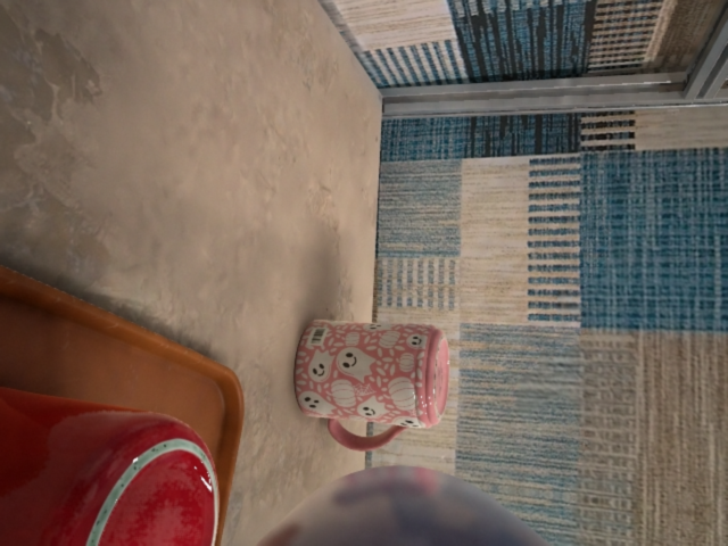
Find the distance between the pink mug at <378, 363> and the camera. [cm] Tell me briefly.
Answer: The camera is 46.6 cm from the pink mug at <378, 363>.
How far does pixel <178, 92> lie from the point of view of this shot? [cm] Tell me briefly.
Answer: The depth is 33.3 cm.
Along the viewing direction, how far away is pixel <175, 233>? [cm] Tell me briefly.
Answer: Looks like 33.3 cm.
